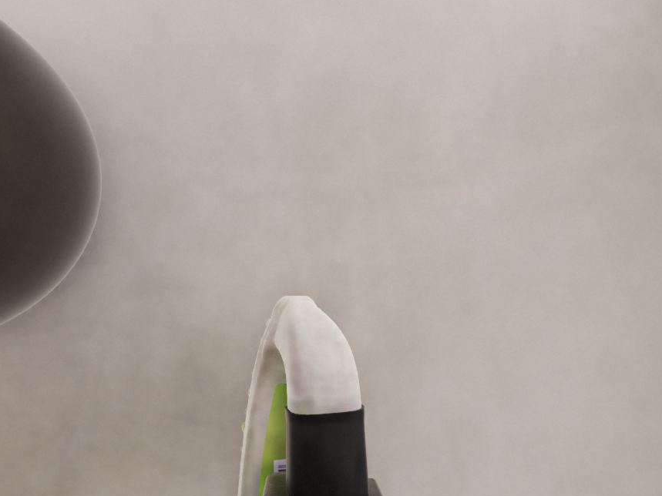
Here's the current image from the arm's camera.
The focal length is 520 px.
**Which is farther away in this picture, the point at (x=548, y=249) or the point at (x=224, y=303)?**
The point at (x=548, y=249) sits farther back.

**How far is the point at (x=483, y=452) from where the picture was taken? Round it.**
That's 10 inches.

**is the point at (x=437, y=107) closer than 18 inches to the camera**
yep

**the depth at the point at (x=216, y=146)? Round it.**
I'd say 9 inches.

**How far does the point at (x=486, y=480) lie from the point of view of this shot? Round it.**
Close to 10 inches.

